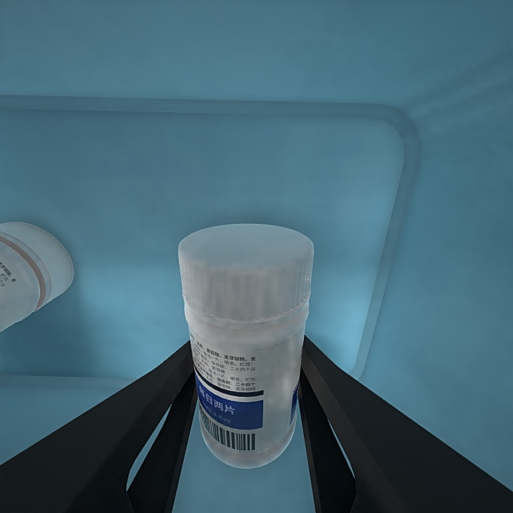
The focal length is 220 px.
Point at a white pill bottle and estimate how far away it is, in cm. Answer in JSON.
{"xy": [250, 393], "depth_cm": 7.1}
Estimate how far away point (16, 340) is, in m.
0.141
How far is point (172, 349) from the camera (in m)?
0.142
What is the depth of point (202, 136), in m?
0.098
